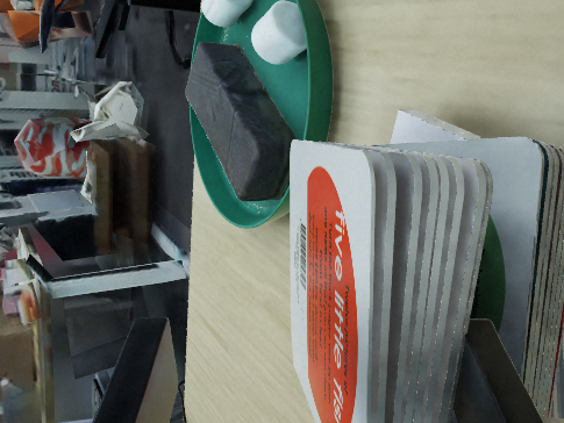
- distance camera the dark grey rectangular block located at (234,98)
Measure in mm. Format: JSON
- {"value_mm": 362}
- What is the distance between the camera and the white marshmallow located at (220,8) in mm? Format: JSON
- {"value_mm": 380}
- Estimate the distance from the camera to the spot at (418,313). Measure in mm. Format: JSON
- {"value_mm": 111}
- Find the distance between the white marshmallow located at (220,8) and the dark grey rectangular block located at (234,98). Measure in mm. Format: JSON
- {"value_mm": 70}
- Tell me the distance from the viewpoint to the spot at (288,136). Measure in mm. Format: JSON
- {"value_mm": 346}
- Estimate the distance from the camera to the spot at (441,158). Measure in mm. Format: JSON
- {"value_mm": 116}
